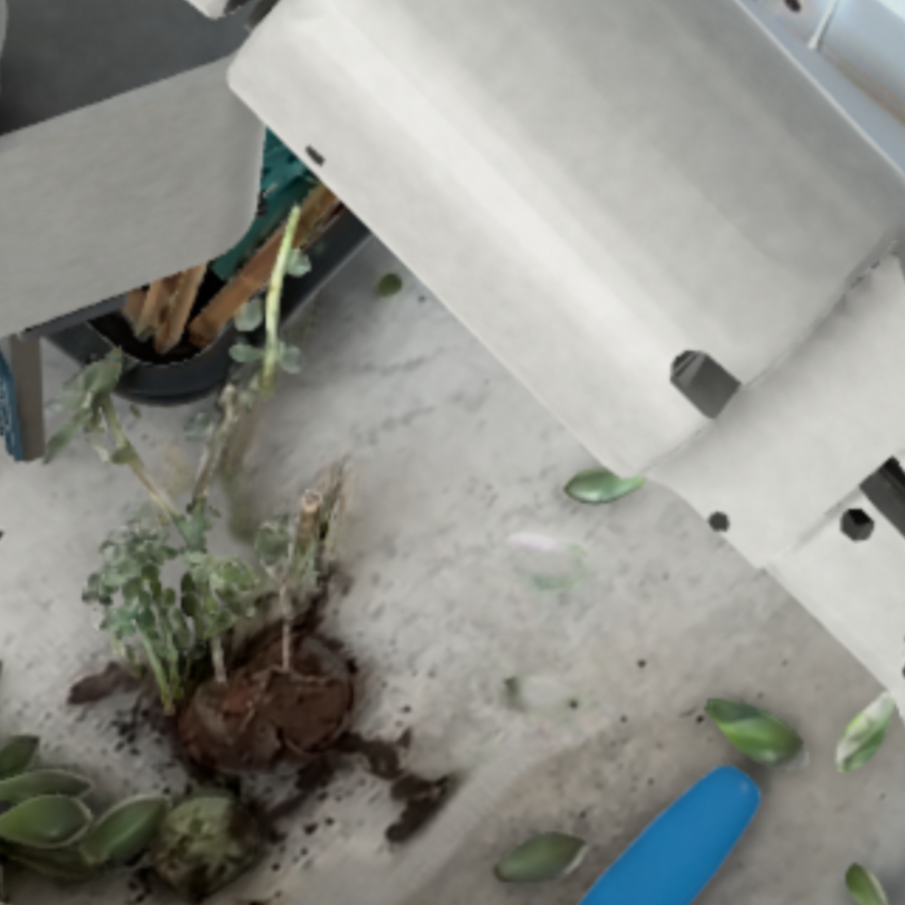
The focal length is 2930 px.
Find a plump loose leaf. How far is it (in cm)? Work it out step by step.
Position in the image: (748, 728)
Edge pixels: (704, 707), (808, 760)
Size in pixels = √((808 − 704)² + (760 − 707)²) = 117 px
Physical size ≈ 3.7 cm
Depth = focal length × physical size / size in pixels = 2930 × 3.7 / 117 = 92.7 cm
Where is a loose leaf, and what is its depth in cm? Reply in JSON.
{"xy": [547, 847], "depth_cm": 90.2}
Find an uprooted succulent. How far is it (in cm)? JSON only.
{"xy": [230, 716], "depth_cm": 88.2}
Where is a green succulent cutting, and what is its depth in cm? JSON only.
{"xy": [188, 861], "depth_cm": 88.1}
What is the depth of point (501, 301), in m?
0.474
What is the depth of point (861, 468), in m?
0.495
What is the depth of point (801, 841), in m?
0.917
